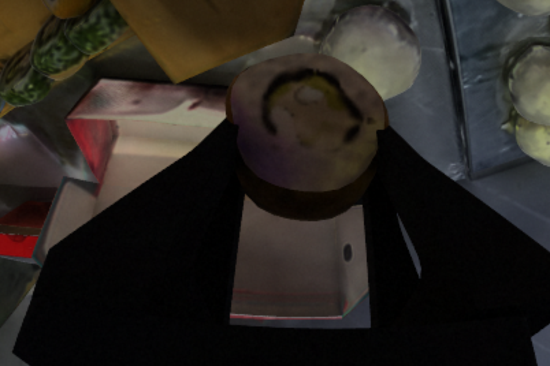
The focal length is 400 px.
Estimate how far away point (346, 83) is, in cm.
10.7
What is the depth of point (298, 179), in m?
0.093
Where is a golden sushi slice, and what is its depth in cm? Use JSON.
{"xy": [289, 164], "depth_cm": 9.5}
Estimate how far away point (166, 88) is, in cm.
29.4
